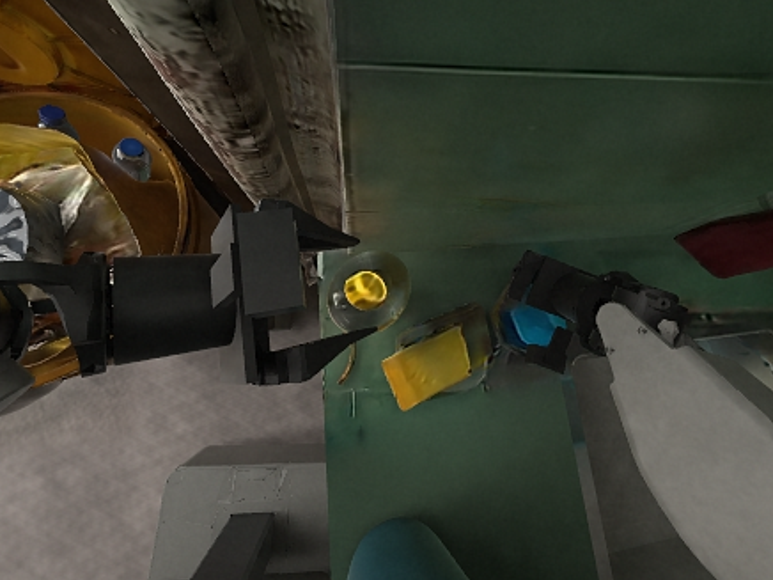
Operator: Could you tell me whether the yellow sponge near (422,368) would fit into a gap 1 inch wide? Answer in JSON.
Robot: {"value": false}
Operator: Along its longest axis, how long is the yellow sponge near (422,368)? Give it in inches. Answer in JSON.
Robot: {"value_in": 4.6}
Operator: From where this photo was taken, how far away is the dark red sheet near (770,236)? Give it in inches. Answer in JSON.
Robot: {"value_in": 14.1}
